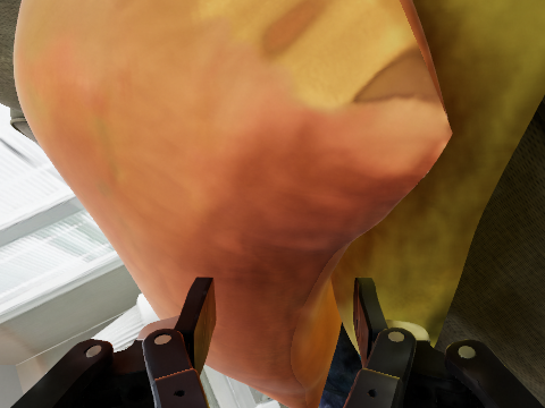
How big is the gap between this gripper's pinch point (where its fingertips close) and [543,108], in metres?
0.151

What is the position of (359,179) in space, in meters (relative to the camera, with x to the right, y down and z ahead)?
(0.021, -0.006, 0.113)

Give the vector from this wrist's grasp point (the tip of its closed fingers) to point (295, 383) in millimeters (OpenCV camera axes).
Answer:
(11, 84, 127)

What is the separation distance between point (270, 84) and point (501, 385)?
9.6 centimetres

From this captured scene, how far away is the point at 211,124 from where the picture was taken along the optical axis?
5.07 inches

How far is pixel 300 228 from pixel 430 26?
0.082 m

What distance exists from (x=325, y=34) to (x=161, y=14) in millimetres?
56

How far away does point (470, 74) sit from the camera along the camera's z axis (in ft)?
0.508

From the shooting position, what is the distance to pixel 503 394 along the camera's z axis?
0.117 meters

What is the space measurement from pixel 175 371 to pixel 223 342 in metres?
0.139

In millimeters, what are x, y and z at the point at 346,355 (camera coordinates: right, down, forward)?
(76, 155, 487)

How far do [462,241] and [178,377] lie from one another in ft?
0.407

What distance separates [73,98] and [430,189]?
136 millimetres

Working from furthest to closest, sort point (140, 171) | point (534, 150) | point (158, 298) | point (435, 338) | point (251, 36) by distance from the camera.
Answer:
point (158, 298), point (534, 150), point (435, 338), point (140, 171), point (251, 36)

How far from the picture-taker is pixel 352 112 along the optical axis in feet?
0.349

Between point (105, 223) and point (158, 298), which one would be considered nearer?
point (105, 223)

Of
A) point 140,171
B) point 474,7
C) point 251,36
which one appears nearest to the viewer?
point 251,36

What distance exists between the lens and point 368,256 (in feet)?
0.720

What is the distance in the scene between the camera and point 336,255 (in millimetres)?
174

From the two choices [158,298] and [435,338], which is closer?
[435,338]

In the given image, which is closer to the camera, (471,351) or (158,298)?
(471,351)

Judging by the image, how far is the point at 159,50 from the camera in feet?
0.455

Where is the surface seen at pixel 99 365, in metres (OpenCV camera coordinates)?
(-0.047, 0.044, 0.134)

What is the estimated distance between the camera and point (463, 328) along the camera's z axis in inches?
17.23

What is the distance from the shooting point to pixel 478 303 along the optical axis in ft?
1.258

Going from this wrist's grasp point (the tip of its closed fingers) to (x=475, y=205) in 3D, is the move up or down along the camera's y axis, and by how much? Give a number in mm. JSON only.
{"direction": "up", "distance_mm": 36}

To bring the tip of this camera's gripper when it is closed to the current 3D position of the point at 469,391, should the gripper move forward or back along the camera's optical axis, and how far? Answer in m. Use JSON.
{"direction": "back", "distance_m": 0.060}
